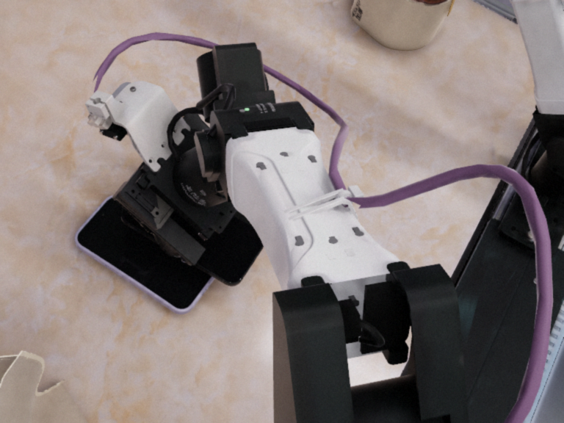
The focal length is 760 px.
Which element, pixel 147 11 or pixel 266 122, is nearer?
pixel 266 122

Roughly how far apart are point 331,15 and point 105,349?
547mm

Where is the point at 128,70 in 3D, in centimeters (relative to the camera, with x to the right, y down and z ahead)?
(-19.1, -17.6, 94.4)

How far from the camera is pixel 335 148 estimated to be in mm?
504

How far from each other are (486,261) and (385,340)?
0.506 m

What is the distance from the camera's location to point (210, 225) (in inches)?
28.11

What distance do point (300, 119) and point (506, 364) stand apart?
0.430 m

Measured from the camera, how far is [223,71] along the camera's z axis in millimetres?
612

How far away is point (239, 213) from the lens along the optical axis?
0.866 m

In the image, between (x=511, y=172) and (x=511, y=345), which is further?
(x=511, y=345)

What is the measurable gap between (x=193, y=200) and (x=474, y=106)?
47.1 cm

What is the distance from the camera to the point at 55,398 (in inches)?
28.73

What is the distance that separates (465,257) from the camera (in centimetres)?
90.2

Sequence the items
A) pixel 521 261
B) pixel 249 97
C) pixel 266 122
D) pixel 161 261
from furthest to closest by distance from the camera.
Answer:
pixel 521 261 > pixel 161 261 > pixel 249 97 > pixel 266 122

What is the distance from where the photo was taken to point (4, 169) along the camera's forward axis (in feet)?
2.799

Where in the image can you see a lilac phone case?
(142, 286)

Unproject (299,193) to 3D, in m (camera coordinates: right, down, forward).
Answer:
(0.011, -0.011, 0.461)

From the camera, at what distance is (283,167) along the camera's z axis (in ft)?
1.600
